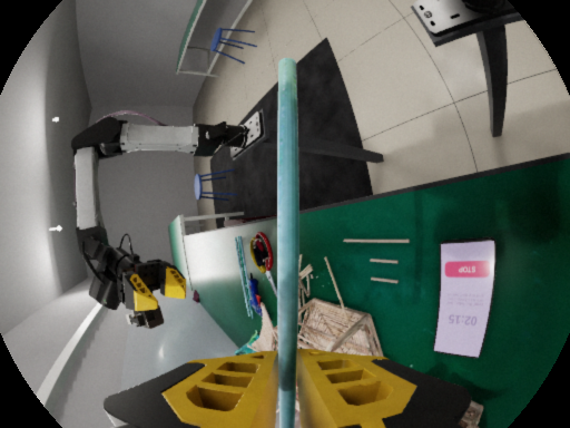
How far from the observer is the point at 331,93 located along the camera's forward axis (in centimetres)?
121.8

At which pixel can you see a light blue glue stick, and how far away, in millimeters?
(284,164), 69 millimeters

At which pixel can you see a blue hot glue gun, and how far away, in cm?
(257, 308), 59.2 cm

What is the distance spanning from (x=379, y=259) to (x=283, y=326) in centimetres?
26.5

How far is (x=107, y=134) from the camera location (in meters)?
0.33

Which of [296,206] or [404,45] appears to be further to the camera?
[404,45]

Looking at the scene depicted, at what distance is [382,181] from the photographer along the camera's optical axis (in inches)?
40.54

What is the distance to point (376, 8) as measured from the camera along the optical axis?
782 millimetres

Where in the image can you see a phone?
[479,261]

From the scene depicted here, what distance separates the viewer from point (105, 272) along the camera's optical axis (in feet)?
1.06

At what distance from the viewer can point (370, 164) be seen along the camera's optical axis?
1079mm

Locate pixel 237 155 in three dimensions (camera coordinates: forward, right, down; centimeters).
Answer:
(63.5, -14.8, -18.2)

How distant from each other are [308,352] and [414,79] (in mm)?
1188

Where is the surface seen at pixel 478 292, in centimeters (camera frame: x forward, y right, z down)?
(16.3, 22.5, 9.2)

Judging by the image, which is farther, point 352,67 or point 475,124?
point 352,67

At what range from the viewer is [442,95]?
67.8 centimetres

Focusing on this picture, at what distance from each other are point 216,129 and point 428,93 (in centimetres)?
95.9

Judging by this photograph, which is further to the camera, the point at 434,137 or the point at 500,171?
the point at 434,137

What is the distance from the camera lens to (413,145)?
857 millimetres

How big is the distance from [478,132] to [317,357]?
1.03 meters
